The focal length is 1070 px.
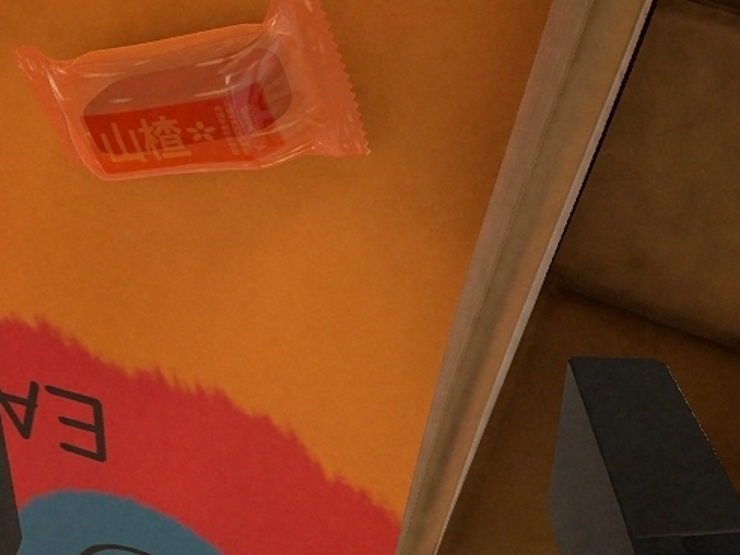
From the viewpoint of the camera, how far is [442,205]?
243 millimetres

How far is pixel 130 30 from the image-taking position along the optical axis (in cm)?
24.4

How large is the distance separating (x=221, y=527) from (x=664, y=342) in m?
0.163

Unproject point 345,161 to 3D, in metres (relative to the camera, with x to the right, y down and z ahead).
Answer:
(-0.006, -0.026, 0.245)

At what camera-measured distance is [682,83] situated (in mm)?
199

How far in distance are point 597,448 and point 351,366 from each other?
0.678ft

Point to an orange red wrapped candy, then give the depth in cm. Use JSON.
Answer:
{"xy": [238, 119], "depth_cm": 22.0}

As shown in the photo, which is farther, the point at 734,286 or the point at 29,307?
the point at 29,307

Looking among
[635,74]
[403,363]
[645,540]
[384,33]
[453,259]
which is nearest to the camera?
[645,540]

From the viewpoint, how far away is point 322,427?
29.4 cm

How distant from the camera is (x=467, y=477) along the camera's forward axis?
18.6 cm

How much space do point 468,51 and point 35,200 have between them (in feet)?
0.416

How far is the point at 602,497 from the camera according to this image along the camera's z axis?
0.072 metres

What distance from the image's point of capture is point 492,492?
0.606ft

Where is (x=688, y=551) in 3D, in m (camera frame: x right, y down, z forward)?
(0.019, 0.017, 0.066)

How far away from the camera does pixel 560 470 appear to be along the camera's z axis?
3.32 inches

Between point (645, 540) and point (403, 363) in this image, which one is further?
point (403, 363)
